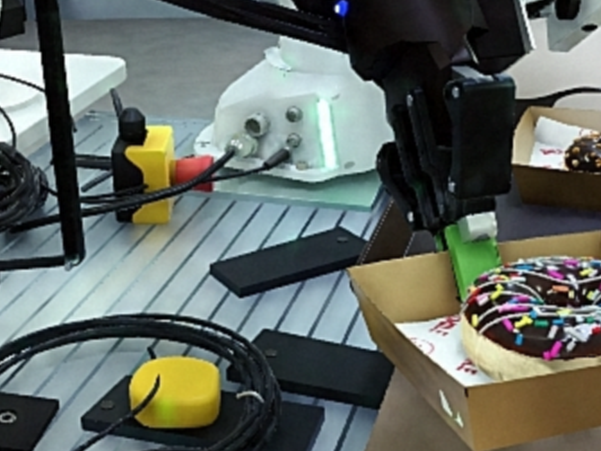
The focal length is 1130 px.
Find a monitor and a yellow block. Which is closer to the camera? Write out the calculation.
Monitor: at (6, 96), depth ~ 135.2 cm
Yellow block: at (182, 403), depth ~ 77.7 cm
Compare the depths: 77.7 < 135.2
Closer to the camera: yellow block
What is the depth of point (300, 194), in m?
1.178
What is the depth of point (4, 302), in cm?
98.5
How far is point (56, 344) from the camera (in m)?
0.883
